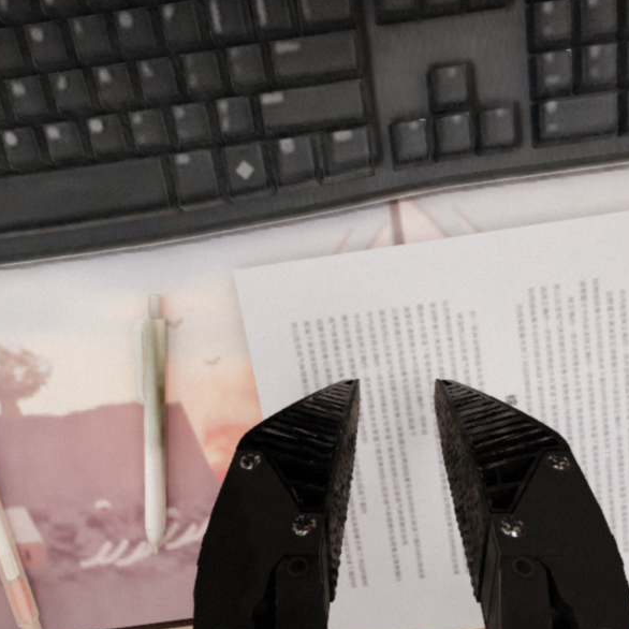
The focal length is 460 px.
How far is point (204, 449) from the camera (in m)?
0.248
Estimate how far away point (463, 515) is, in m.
0.118
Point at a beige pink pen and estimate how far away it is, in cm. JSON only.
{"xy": [27, 616], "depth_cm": 25.3}
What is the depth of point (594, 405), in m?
0.233
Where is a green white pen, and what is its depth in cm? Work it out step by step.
Position in the image: (156, 388)
Edge pixels: (149, 294), (149, 543)
Size in pixels = 543 - 294 = 249 px
Actual size ~ 13.6 cm
Distance from the camera = focal length * actual size / size in pixels = 460 * 13.6 / 249 = 25.1 cm
